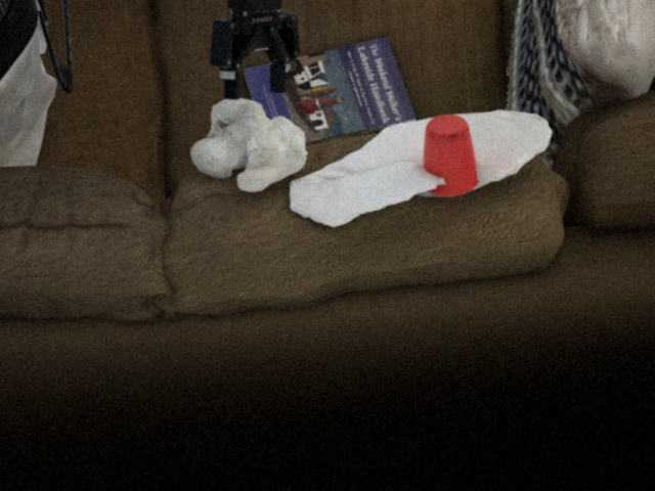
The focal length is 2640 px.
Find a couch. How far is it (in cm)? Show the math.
Location: (113, 254)
Endpoints: (89, 169), (89, 316)
Size in the image = 316 - 169 = 147 px
Real size: about 20.0 cm
Depth = focal length * real size / size in the image = 2640 * 20.0 / 147 = 359.2 cm
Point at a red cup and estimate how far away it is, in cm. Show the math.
Location: (454, 157)
Endpoints: (443, 114), (453, 196)
Size in the image = sqrt((453 - 443)^2 + (196 - 114)^2) = 83 px
Real size: about 10.5 cm
Depth = focal length * real size / size in the image = 2640 * 10.5 / 83 = 334.0 cm
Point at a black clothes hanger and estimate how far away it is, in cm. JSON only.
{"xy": [63, 82], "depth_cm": 359.1}
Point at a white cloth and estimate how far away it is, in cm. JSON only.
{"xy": [364, 181], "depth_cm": 338.4}
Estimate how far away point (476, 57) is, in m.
4.021
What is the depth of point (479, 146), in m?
3.459
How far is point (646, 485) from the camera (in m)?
3.913
